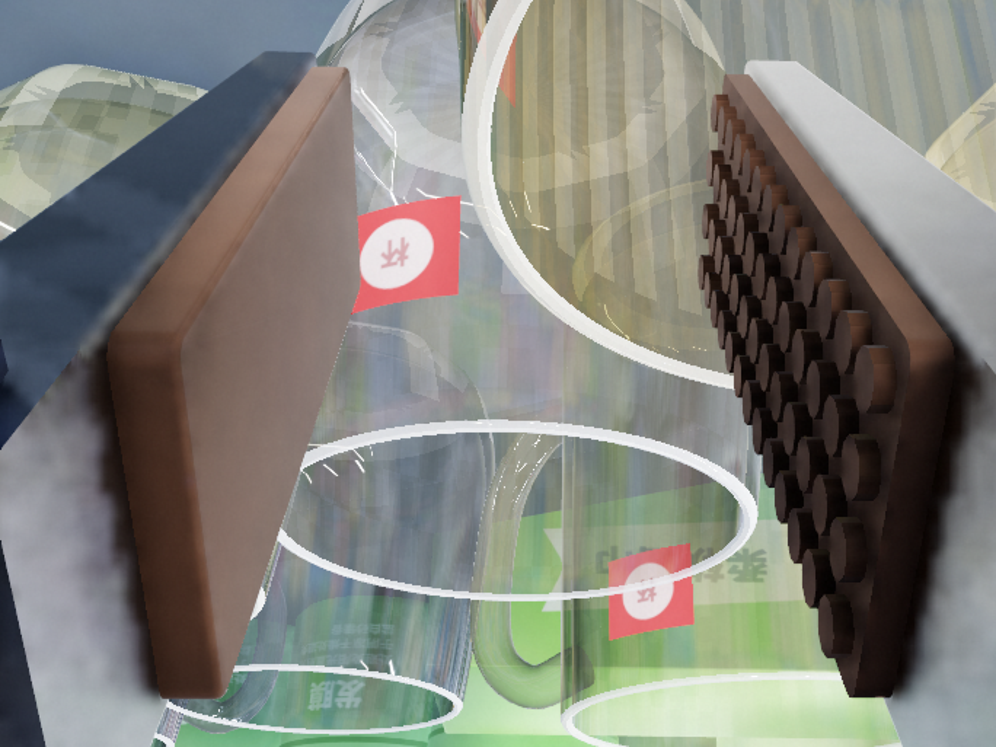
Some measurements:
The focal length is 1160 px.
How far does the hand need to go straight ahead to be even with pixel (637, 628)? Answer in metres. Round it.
0.07
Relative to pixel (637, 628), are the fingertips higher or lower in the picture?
higher
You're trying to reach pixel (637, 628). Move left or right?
right
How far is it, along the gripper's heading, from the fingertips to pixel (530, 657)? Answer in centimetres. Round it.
24
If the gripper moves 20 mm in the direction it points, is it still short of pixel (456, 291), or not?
yep
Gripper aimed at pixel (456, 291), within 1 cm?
nope
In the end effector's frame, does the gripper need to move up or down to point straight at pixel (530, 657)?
down
